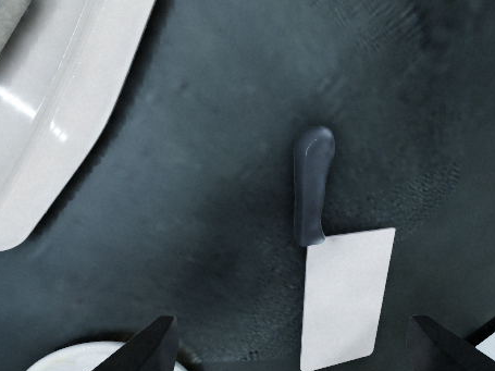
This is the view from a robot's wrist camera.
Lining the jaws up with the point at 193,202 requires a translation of 4cm to the left and 1cm up.
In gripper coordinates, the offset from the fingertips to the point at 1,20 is 9cm to the left, 8cm up and 5cm forward.
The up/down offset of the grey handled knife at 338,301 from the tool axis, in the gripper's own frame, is 5cm down.
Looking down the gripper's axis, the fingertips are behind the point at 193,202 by 8cm.
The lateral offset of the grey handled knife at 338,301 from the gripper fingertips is 3cm to the right.
